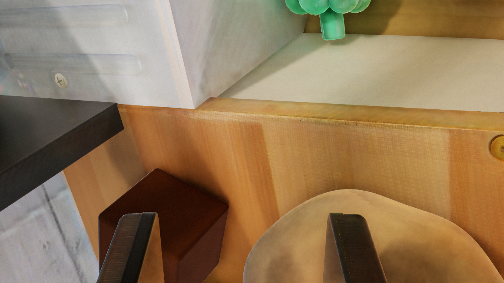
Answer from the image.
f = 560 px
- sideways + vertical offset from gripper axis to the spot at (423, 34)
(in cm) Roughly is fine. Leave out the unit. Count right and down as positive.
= 7, -1
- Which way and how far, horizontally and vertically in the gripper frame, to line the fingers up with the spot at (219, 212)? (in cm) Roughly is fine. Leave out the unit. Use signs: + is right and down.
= -1, 4
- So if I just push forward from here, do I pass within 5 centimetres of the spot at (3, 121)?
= no
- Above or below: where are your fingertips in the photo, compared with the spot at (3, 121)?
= below
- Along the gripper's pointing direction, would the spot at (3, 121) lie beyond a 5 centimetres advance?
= yes
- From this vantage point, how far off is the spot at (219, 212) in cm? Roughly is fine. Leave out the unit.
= 21
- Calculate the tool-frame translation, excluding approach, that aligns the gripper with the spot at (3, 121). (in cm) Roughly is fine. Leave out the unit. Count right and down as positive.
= -10, 2
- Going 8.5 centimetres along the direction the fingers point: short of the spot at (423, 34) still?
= yes
